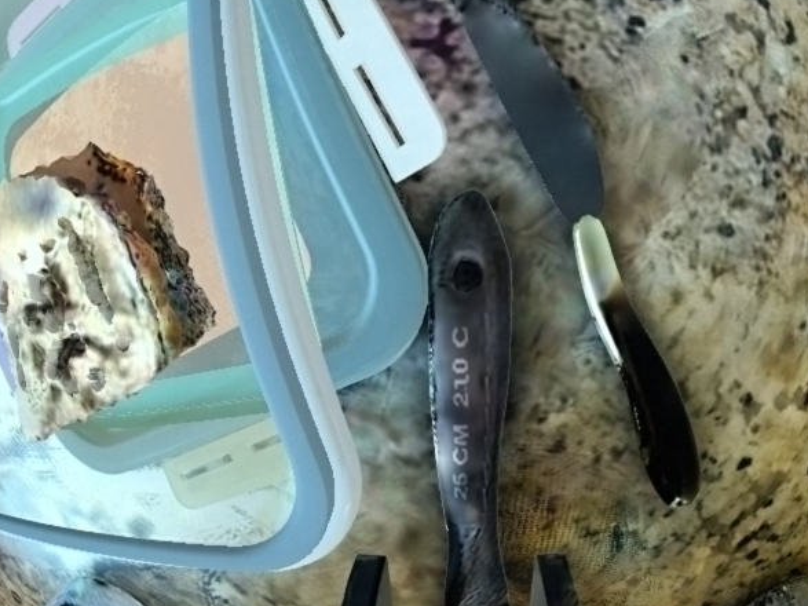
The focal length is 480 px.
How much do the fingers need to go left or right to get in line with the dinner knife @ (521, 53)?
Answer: right 1.8 cm
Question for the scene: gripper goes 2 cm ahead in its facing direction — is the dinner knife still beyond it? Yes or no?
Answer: yes
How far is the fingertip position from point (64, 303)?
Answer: 13.1 cm
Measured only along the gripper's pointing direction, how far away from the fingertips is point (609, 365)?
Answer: 5.3 cm
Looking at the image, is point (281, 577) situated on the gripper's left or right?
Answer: left
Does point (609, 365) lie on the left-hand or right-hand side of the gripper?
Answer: right
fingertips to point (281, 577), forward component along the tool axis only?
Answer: 5.2 cm
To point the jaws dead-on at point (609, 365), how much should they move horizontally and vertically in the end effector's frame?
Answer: right 4.8 cm, up 3.7 cm
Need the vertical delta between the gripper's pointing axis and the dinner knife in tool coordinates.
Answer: up 13.3 cm
